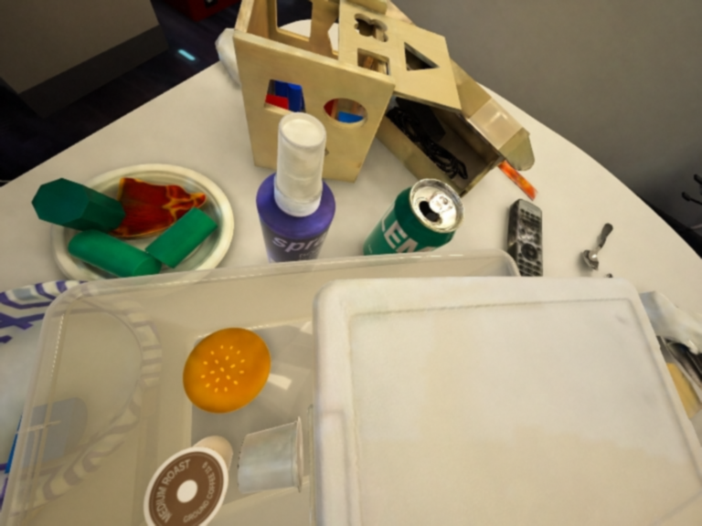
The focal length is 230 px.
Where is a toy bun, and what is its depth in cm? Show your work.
Position in the image: (223, 369)
Endpoints: (198, 342), (254, 398)
Apparent size = sqrt((254 - 198)**2 + (398 - 342)**2) = 79 px
True size ~ 7.2 cm
Distance = focal length * true size / apparent size = 230 * 7.2 / 79 = 21.0 cm
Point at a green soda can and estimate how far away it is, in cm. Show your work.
Position in the image: (411, 227)
Endpoints: (389, 207), (441, 246)
Apparent size = sqrt((441 - 389)**2 + (246 - 207)**2) = 65 px
True size ~ 6.0 cm
Distance = focal length * true size / apparent size = 230 * 6.0 / 65 = 21.2 cm
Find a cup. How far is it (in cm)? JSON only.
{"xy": [190, 482], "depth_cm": 15.8}
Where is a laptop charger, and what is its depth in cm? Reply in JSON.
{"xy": [421, 120], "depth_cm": 36.1}
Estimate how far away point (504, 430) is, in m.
0.149
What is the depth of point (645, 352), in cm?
21.6
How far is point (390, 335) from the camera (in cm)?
14.3
